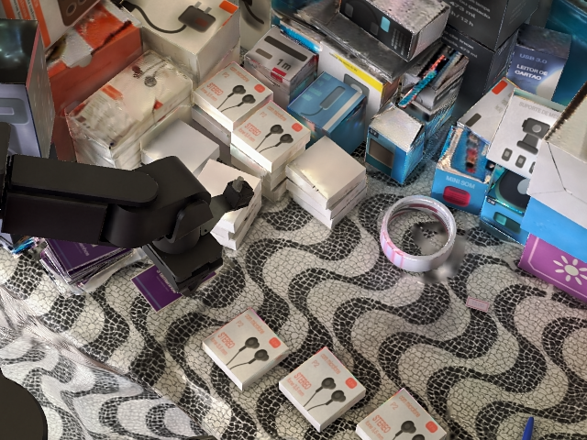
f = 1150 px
Depth of pixel (481, 276) from the viewer? Give it in feet. No need to be exact. Return JSON.
Answer:
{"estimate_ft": 5}
What's the straight distance from pixel (91, 357) over to pixel (528, 49)? Give it in feet. No need to be exact. Return JSON.
Answer:
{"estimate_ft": 2}
how far away is pixel (528, 49) from the camera in this shot
Give it in feet. No need to be exact. Return JSON.
Answer:
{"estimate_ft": 5}
